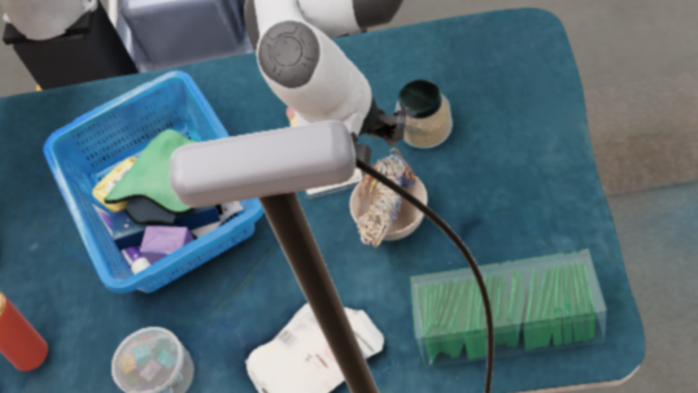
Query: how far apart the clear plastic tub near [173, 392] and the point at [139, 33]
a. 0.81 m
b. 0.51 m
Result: a
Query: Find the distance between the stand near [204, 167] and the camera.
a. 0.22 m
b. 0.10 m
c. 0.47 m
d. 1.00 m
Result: c
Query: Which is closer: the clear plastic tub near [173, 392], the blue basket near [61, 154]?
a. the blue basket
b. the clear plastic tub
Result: b
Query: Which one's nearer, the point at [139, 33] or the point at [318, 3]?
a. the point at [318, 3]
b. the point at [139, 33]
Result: a
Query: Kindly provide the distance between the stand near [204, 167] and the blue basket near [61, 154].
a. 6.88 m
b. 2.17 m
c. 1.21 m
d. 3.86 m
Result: c
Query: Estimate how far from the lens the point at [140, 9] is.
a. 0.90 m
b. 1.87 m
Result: b
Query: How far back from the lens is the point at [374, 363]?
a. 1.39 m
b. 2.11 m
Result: a
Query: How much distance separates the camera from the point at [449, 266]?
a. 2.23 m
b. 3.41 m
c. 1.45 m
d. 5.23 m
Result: c
